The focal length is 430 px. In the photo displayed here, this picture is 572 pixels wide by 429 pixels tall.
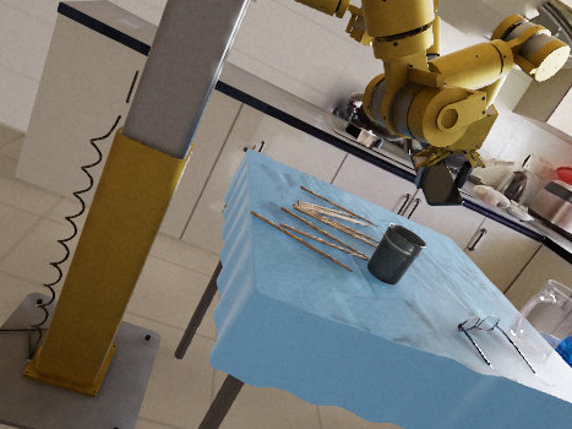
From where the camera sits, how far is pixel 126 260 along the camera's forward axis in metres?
1.02

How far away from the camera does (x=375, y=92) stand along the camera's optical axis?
0.60 meters

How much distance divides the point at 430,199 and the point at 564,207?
1624 mm

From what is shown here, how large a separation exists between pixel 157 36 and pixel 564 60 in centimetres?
71.5

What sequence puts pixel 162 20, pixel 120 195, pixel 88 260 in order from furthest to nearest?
pixel 88 260 > pixel 120 195 > pixel 162 20

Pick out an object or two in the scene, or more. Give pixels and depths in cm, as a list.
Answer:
- eyeglasses (488, 325): 88.1 cm
- rice cooker (555, 207): 221.3 cm
- dark grey cup (396, 251): 83.7 cm
- clear mug (560, 307): 83.2 cm

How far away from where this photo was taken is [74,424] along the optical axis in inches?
42.58

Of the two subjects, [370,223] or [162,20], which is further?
[370,223]

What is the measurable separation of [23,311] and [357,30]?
4.332 ft

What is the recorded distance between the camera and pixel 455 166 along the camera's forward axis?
222.2 cm

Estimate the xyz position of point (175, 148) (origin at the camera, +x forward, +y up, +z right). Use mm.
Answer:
(924, 143, -239)

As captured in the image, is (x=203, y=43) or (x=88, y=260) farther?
(x=88, y=260)

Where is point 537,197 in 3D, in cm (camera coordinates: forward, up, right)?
(235.0, 9.3, 136.1)

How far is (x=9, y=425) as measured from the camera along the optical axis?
1.02 metres

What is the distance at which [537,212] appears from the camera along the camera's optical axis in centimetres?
229.6

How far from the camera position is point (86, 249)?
100.0cm

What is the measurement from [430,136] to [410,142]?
1.746 ft

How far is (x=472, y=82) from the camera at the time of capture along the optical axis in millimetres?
642
